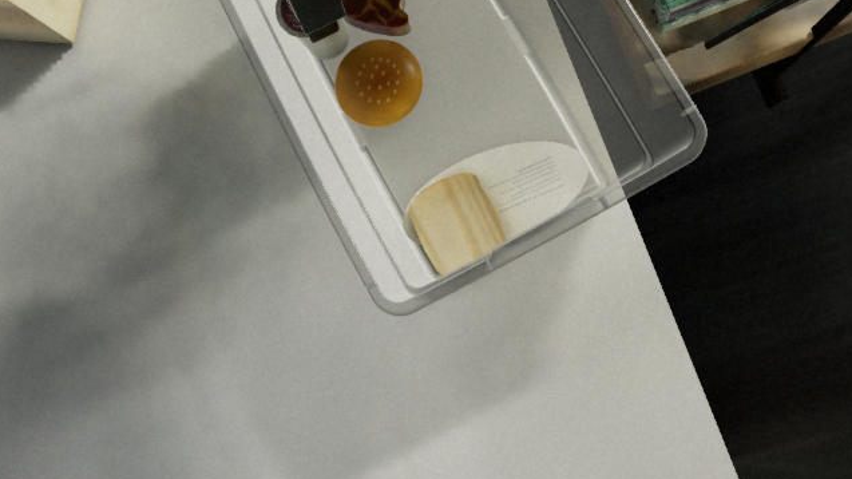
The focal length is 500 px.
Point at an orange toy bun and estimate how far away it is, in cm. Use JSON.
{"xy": [376, 98], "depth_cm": 38.4}
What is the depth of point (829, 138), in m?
1.358
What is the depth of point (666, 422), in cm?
35.2
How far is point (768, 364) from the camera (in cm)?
131.8
